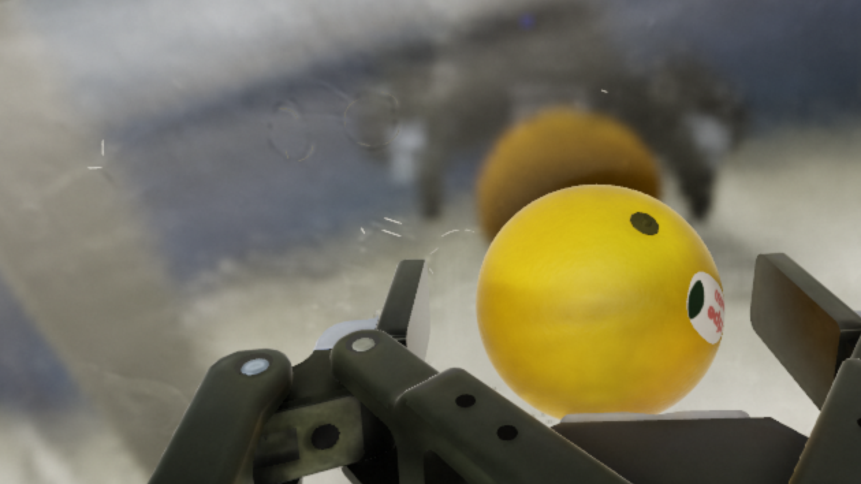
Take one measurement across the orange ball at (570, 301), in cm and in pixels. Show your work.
Real span ≈ 5.8 cm
Endpoints: (475, 307), (722, 293)
Span in the image = √((722 - 475)² + (307 - 293)²) = 247 px
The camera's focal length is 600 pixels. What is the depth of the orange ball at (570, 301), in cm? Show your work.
Depth = focal length · real span / span in the image = 600 · 5.8 / 247 = 14.1 cm
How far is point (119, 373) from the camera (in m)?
0.195
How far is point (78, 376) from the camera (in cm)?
19.4
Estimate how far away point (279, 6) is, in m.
0.154
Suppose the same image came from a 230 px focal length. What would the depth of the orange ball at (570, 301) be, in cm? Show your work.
Depth = focal length · real span / span in the image = 230 · 5.8 / 247 = 5.4 cm
